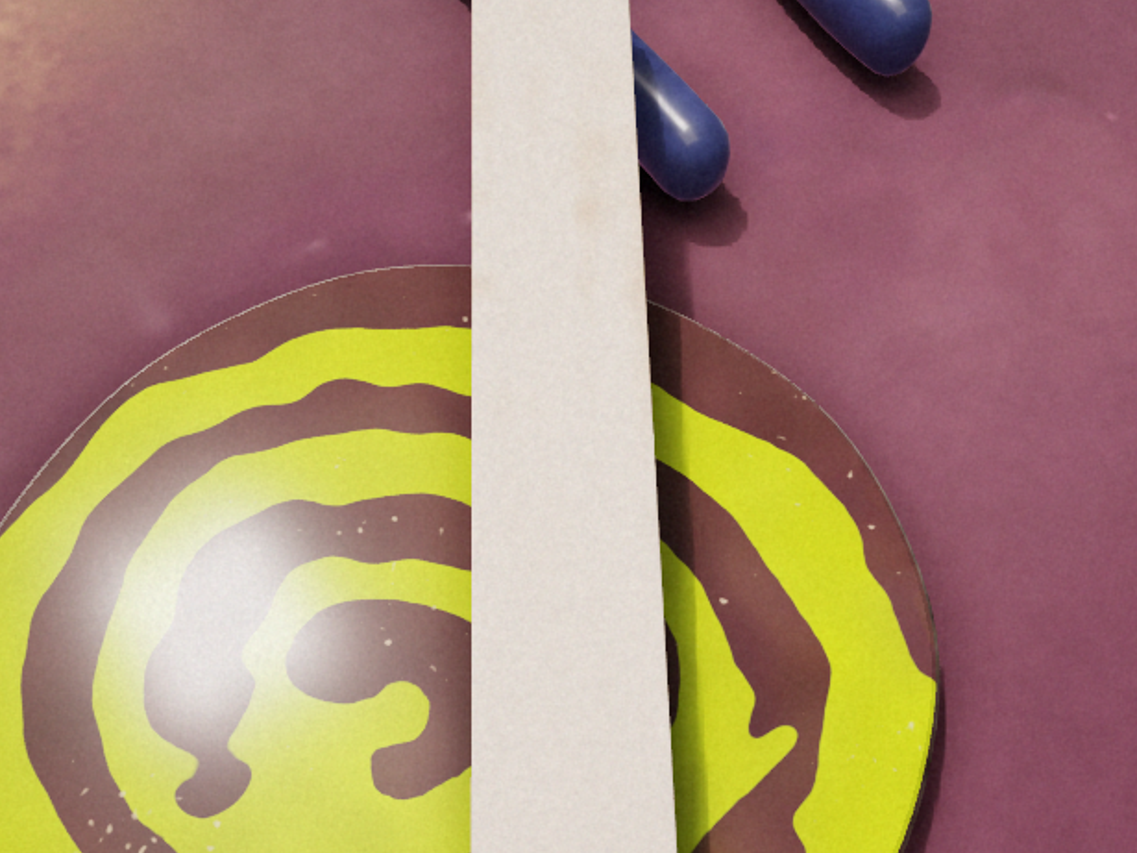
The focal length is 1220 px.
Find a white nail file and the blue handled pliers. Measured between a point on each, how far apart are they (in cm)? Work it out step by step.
White nail file: at (588, 639), depth ≈ 12.3 cm
Blue handled pliers: at (868, 26), depth ≈ 17.4 cm
Difference across the image ≈ 9.5 cm
Depth difference = 17.4 − 12.3 = 5.1 cm
Total distance = √(difference across the image² + depth difference²) = √(9.5² + 5.1²) = 10.8 cm
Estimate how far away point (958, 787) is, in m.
0.142
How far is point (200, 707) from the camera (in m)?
0.137
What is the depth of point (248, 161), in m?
0.177
